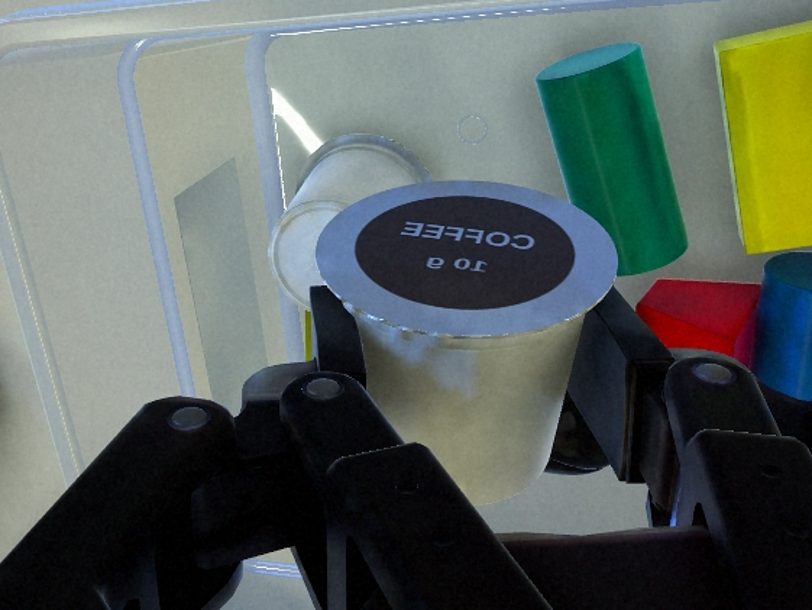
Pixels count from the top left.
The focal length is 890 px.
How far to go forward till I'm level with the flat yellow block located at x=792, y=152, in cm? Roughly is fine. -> about 7 cm
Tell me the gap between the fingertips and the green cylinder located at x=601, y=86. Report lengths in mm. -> about 96 mm
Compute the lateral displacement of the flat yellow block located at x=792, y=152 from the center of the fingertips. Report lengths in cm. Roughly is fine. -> right by 10 cm
